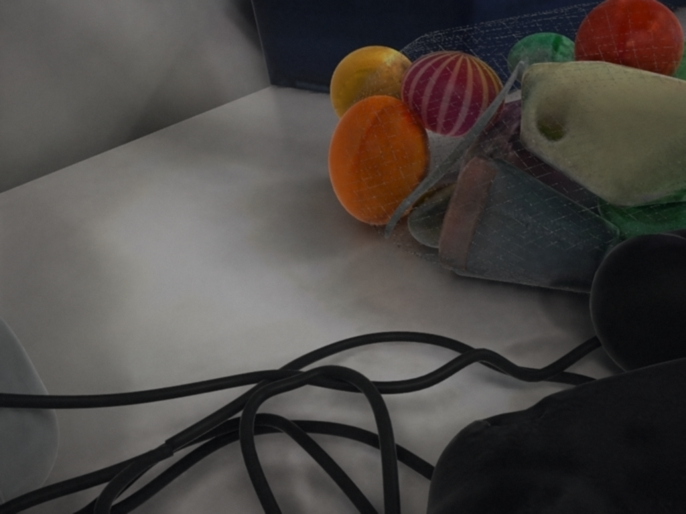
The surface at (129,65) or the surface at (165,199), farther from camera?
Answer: the surface at (129,65)
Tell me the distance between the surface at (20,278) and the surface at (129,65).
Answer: roughly 25.0 centimetres
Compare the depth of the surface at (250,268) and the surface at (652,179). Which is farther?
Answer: the surface at (250,268)
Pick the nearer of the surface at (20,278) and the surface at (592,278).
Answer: the surface at (592,278)
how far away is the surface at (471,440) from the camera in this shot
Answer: roughly 15.5 centimetres
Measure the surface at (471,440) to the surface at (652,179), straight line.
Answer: roughly 12.9 centimetres
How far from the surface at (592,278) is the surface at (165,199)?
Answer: roughly 27.5 centimetres
